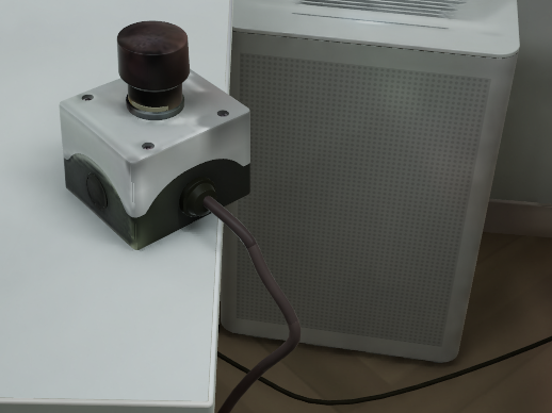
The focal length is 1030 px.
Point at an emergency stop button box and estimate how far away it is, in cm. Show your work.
Position in the image: (161, 128)
Edge pixels: (79, 199), (216, 86)
Size in the image = √((216 − 79)² + (199 − 86)²) = 178 px
Real size ≈ 9.9 cm
Distance = focal length × real size / size in the image = 1030 × 9.9 / 178 = 57.3 cm
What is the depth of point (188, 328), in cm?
50.1
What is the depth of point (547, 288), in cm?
159.9
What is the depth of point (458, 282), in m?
1.361
